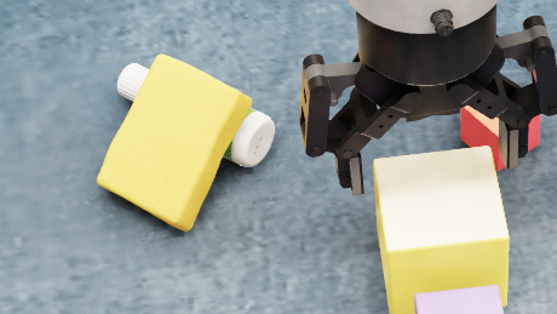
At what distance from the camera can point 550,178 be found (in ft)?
3.77

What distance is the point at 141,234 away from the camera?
1.15 metres

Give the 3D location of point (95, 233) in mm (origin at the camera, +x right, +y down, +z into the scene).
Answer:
(-120, 50, 1153)

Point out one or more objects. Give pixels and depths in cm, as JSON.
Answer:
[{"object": "yellow sponge", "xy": [179, 167], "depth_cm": 113.0}, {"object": "yellow cube", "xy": [431, 223], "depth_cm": 104.3}]

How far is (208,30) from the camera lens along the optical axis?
4.146 ft

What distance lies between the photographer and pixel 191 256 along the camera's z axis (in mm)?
1134

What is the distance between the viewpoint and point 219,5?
50.37 inches

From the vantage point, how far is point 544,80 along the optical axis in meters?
0.99

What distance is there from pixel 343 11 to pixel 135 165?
8.45 inches

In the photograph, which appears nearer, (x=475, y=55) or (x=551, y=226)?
(x=475, y=55)

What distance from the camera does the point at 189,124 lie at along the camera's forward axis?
3.725 feet

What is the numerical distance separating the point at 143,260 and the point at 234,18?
0.721 feet

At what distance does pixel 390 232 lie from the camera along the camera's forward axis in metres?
1.04

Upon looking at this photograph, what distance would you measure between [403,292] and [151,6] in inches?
13.21

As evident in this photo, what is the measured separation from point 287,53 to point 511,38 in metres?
0.29

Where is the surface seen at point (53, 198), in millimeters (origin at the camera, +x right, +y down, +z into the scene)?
(-150, 27, 1176)
